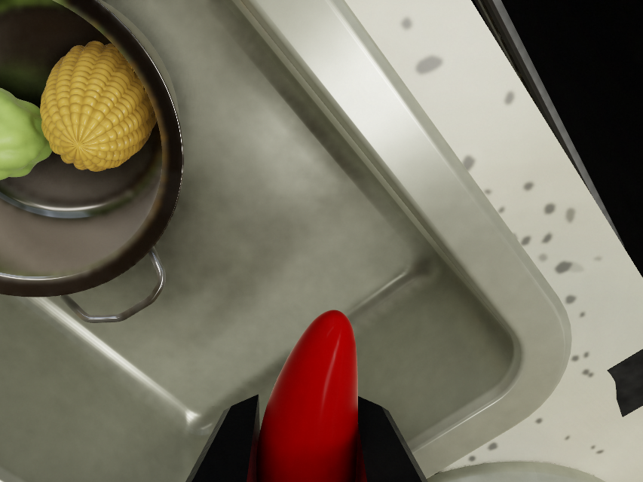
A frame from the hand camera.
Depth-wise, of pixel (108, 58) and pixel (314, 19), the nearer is pixel (314, 19).
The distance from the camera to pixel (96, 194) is 8 inches.
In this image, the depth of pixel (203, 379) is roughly 10 inches.
